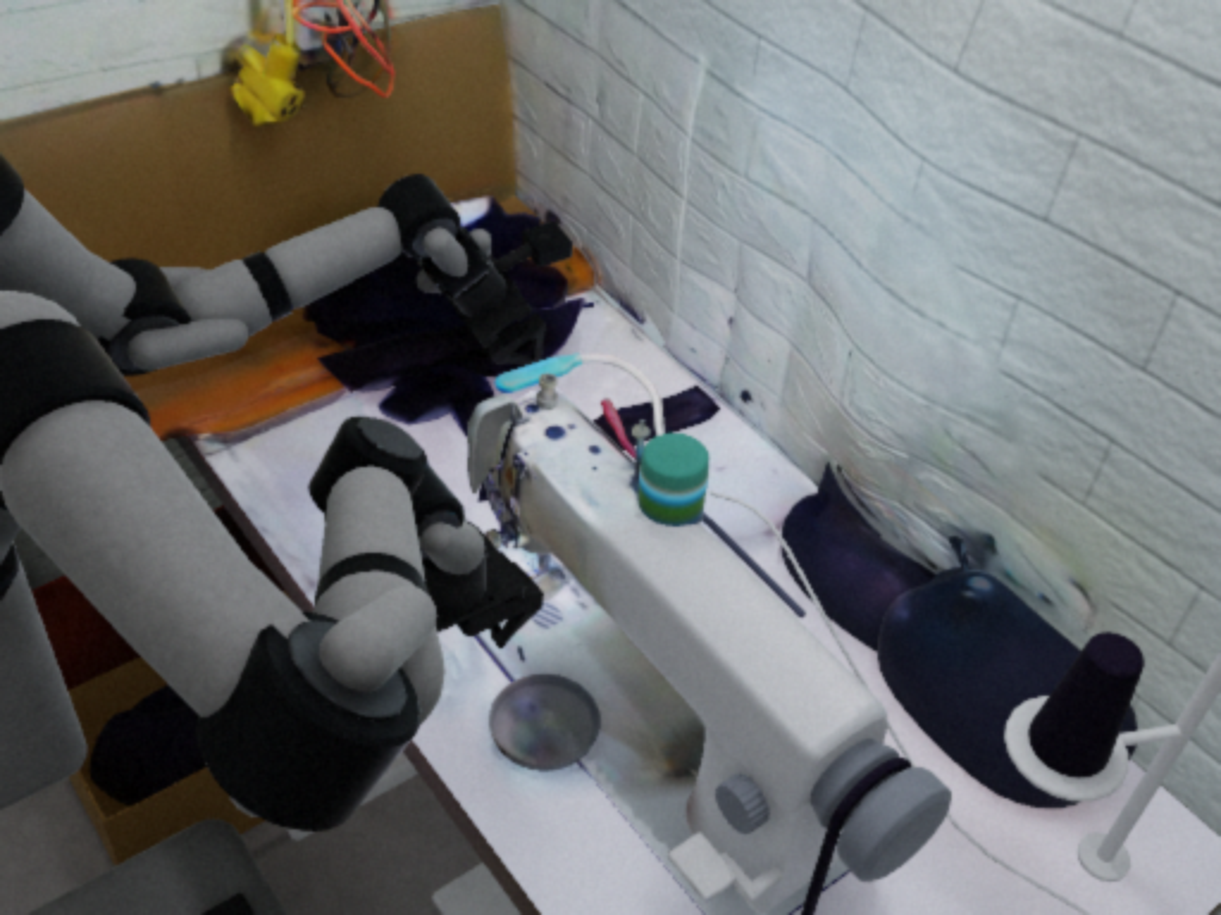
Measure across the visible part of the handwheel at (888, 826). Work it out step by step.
Physical span ≈ 8.9 cm
Edge pixels: (848, 867), (936, 778)
Span in the image = √((936 − 848)² + (867 − 778)²) = 125 px
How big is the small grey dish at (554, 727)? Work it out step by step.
Physical span ≈ 9.9 cm
Edge pixels: (489, 723), (600, 723)
Span in the image = 600 − 489 = 111 px
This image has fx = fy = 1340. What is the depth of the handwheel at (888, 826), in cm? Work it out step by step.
Depth = focal length × physical span / span in the image = 1340 × 8.9 / 125 = 95.4 cm
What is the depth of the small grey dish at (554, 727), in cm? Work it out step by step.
Depth = focal length × physical span / span in the image = 1340 × 9.9 / 111 = 119.5 cm
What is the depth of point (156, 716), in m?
1.848
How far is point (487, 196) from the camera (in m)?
1.693
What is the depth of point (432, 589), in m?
0.991
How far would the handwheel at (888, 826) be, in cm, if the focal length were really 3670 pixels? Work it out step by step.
Depth = focal length × physical span / span in the image = 3670 × 8.9 / 125 = 261.3 cm
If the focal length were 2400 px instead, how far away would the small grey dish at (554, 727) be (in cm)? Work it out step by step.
Depth = focal length × physical span / span in the image = 2400 × 9.9 / 111 = 214.1 cm
